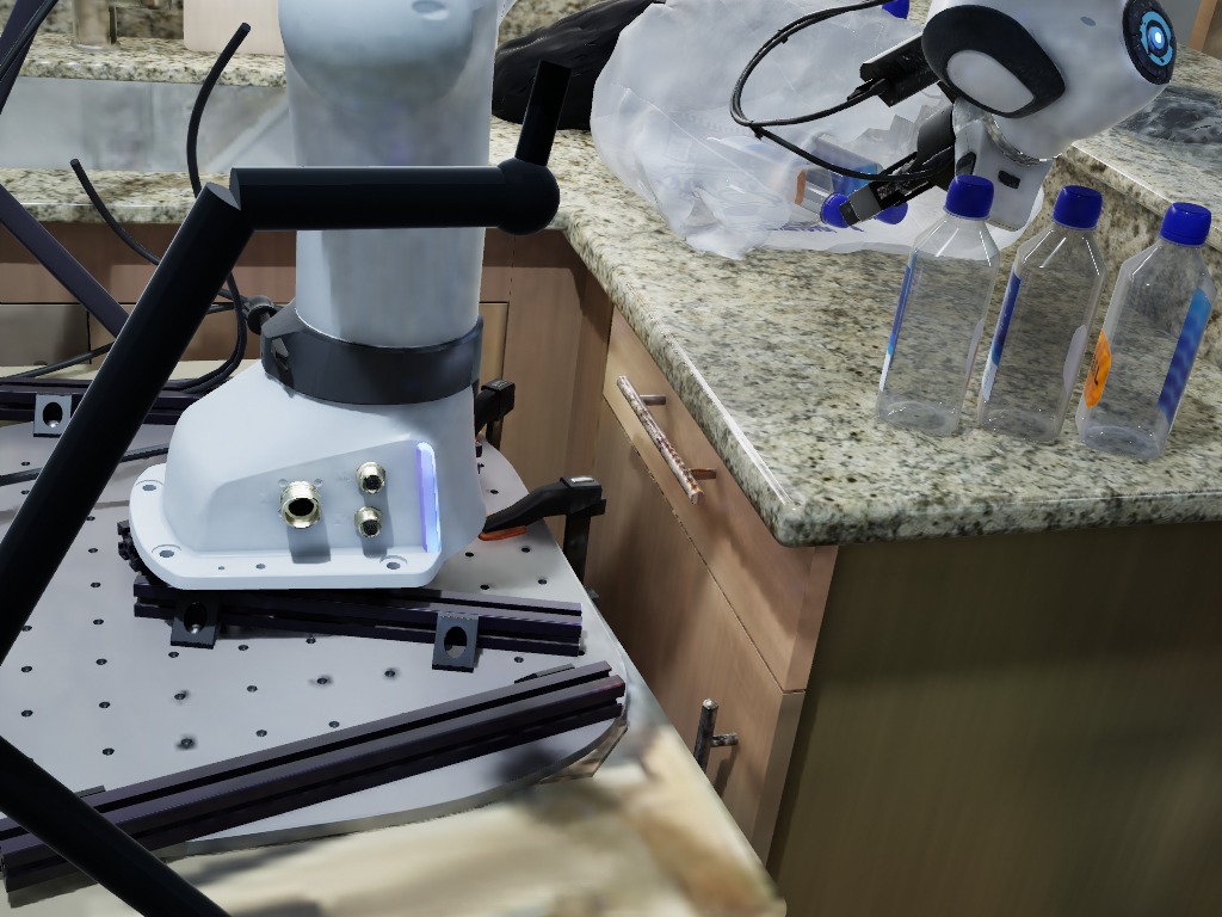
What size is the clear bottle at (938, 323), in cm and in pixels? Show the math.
True size ≈ 15.6 cm
Edge pixels: (912, 428), (965, 216)
Apparent size = √((965 − 912)² + (428 − 216)²) = 219 px
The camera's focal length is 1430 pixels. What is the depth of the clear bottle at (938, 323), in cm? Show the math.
Distance = focal length × true size ÷ apparent size = 1430 × 15.6 ÷ 219 = 101.9 cm
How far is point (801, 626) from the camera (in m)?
0.993
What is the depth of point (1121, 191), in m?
1.321
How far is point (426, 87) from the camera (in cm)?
69.3
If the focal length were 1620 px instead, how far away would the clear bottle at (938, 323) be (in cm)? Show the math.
Distance = focal length × true size ÷ apparent size = 1620 × 15.6 ÷ 219 = 115.4 cm
